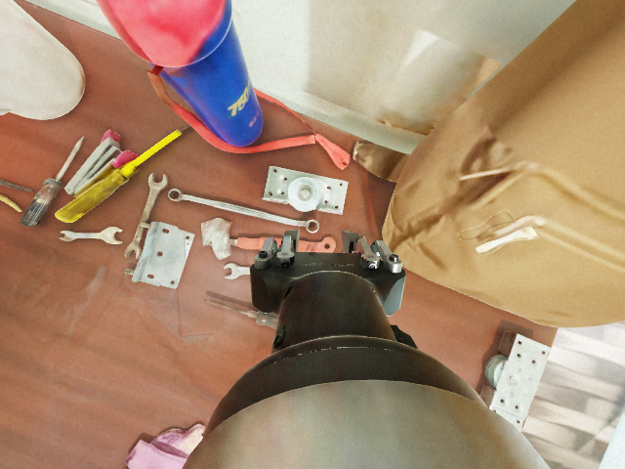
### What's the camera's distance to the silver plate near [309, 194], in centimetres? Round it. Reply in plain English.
In camera coordinates, the silver plate near [309, 194] has a depth of 27 cm.

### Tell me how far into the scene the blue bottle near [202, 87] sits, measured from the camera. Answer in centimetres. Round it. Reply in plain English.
Looking through the camera, the blue bottle near [202, 87] is about 17 cm away.

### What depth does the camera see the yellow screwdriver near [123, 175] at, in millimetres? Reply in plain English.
Along the camera's viewing axis, the yellow screwdriver near [123, 175] is 277 mm out.

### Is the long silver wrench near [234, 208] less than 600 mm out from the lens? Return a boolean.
true

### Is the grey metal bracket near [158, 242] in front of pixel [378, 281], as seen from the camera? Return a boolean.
false

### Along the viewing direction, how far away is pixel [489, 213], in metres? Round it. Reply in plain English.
The distance from the camera to pixel [489, 213] is 0.17 m.

